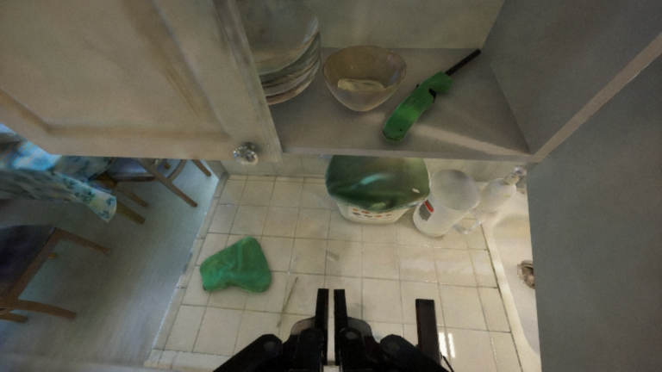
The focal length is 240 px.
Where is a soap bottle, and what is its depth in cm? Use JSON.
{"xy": [507, 189], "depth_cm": 73.2}
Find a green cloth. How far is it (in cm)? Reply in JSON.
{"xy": [250, 272], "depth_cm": 74.2}
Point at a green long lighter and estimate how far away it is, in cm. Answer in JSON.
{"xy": [421, 101], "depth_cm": 37.5}
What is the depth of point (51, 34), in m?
0.222
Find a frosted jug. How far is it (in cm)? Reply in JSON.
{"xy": [442, 215], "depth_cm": 65.9}
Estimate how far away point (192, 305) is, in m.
0.707
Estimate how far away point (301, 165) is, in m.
0.888
